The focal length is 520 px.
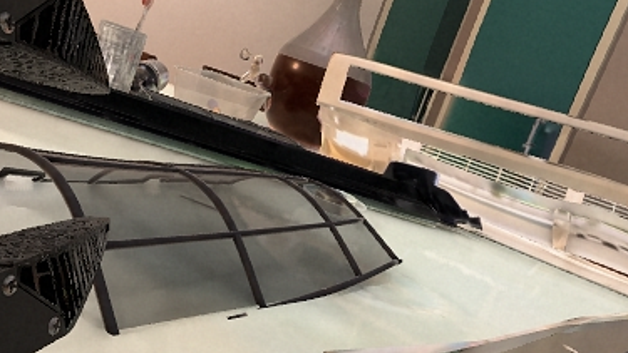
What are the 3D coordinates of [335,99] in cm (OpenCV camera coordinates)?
(3.7, -13.6, 91.5)

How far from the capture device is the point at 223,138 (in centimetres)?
71.7

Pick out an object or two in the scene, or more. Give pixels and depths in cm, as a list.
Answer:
- dark grey filter mesh [158,270]: 29.2 cm

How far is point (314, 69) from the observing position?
3.680ft

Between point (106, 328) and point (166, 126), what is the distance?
1.554 feet

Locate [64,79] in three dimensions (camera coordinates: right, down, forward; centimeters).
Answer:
(-7.9, -3.1, 16.0)

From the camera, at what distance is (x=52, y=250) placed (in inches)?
5.41

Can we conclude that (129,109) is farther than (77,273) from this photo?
Yes

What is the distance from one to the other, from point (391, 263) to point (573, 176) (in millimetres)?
437

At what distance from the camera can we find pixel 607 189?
76.0 centimetres

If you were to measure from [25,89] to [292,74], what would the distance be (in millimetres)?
601

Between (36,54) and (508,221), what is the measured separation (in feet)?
3.173

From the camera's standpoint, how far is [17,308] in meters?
0.123

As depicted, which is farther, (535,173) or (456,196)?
(456,196)

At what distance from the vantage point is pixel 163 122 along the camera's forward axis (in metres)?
0.693

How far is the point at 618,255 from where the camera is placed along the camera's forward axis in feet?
2.930

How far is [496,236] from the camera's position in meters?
0.890
